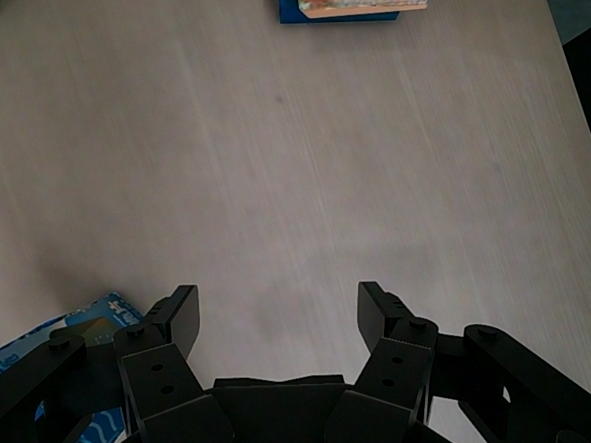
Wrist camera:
- true distance point (511, 350) to point (360, 376): 5 centimeters
- viewer distance to point (105, 436): 20 centimeters
- sensor-to-point (274, 145) distance: 32 centimeters
- camera-to-point (139, 199) distance: 32 centimeters
- which farther point (55, 79) or point (360, 376): point (55, 79)
- distance camera to point (511, 350): 9 centimeters
